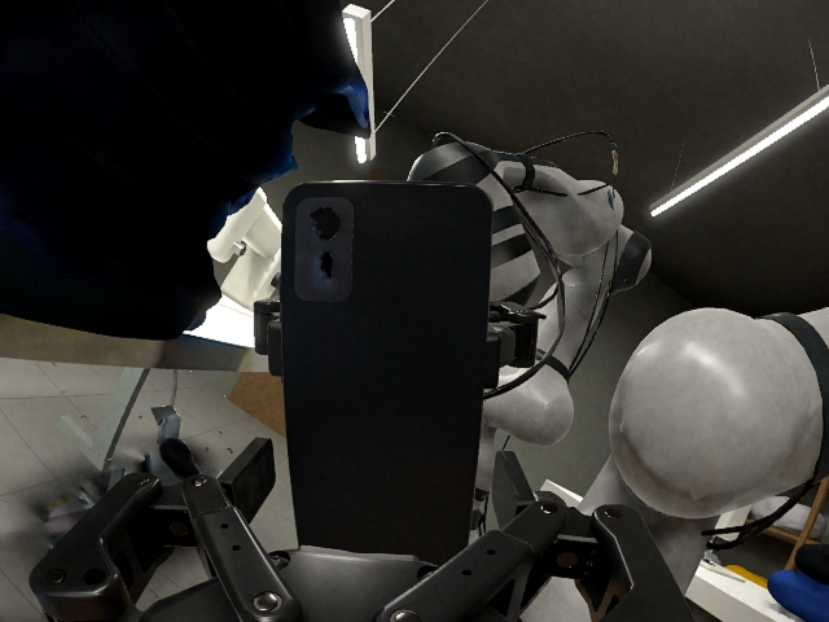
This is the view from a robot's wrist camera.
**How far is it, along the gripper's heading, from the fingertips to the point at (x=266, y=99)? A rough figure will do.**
Moving straight along its axis, the tool tip reaches the level of the point at (x=266, y=99) after 7 cm.

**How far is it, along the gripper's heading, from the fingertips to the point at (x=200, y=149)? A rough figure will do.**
Moving straight along its axis, the tool tip reaches the level of the point at (x=200, y=149) after 5 cm.

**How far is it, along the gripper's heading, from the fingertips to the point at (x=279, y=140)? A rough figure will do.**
Moving straight along its axis, the tool tip reaches the level of the point at (x=279, y=140) after 8 cm.

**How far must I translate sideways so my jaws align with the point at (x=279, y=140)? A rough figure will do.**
The lateral offset of the point at (x=279, y=140) from the gripper fingertips is 7 cm left.

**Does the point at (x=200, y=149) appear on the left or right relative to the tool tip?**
The side of the gripper that the point at (x=200, y=149) is on is the left.

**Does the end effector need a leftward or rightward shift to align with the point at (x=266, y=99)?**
Relative to the end effector, the point at (x=266, y=99) falls on the left.

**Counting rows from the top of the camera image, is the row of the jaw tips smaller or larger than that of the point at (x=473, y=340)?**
The row number is larger for the jaw tips.

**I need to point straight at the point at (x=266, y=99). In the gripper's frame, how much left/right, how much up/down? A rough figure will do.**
The sideways and vertical offset from the gripper's axis to the point at (x=266, y=99) is 8 cm left and 18 cm up.

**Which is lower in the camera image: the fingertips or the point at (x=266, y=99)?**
The fingertips are lower in the camera image.

